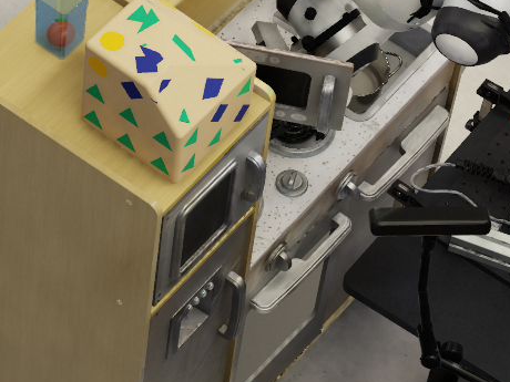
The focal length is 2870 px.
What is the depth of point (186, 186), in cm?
408.8
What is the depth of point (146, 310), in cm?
424.2
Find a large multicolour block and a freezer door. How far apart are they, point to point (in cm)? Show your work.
Large multicolour block: pixel (202, 80), depth ~ 401.7 cm
Freezer door: pixel (210, 225), depth ~ 426.8 cm
Gap in the image plane ~ 20.1 cm
Depth gap = 426.8 - 401.7 = 25.1 cm
Straight-line distance = sqrt(gap in the image plane**2 + depth gap**2) = sqrt(20.1**2 + 25.1**2) = 32.2 cm
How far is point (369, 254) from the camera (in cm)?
443.0
